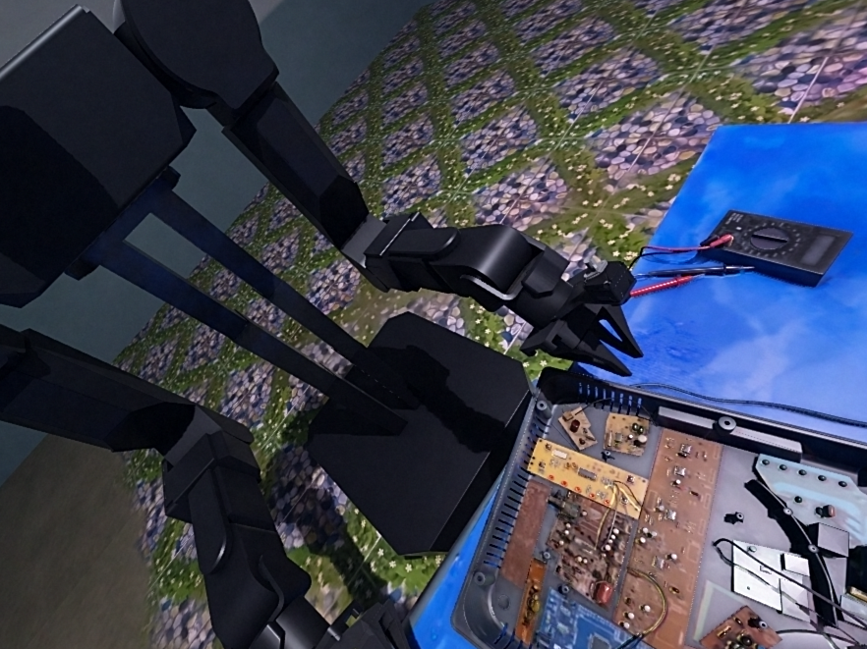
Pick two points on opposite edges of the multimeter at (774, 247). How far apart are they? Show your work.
True size ≈ 7.2 cm
Edge pixels: (769, 275), (780, 219)
Size in the image = √((780 − 769)² + (275 − 219)²) = 57 px
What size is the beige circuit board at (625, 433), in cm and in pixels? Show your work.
True size ≈ 4.4 cm
Edge pixels: (622, 452), (630, 415)
Size in the image = √((630 − 622)² + (452 − 415)²) = 38 px
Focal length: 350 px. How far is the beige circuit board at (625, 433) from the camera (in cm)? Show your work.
Depth = focal length × true size / size in the image = 350 × 4.4 / 38 = 40.5 cm
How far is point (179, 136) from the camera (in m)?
0.36
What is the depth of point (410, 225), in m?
0.52
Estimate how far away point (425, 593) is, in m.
0.42
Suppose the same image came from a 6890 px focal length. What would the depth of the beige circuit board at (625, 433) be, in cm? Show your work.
Depth = focal length × true size / size in the image = 6890 × 4.4 / 38 = 797.8 cm
